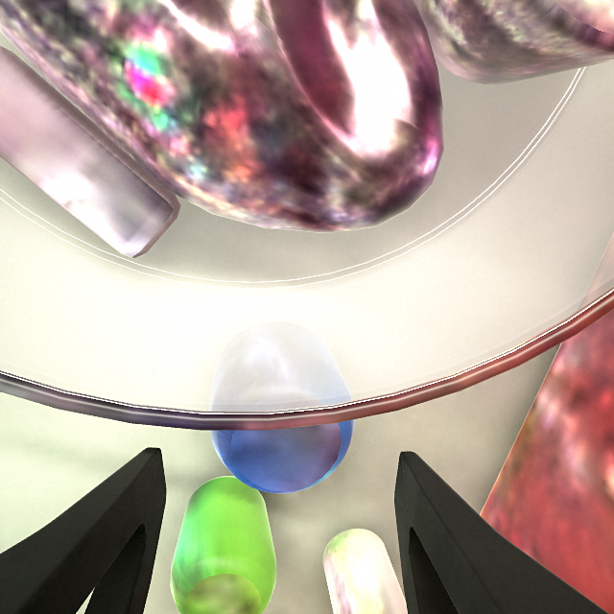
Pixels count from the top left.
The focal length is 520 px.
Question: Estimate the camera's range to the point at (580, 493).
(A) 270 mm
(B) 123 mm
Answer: B

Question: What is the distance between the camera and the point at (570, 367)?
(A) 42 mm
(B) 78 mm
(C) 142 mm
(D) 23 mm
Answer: C

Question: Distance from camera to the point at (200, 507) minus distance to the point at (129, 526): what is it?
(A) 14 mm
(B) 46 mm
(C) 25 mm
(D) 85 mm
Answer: B

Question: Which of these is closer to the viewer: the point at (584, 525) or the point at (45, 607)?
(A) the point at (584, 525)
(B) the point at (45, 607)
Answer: B

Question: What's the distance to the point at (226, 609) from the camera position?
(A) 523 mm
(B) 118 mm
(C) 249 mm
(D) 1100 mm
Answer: B

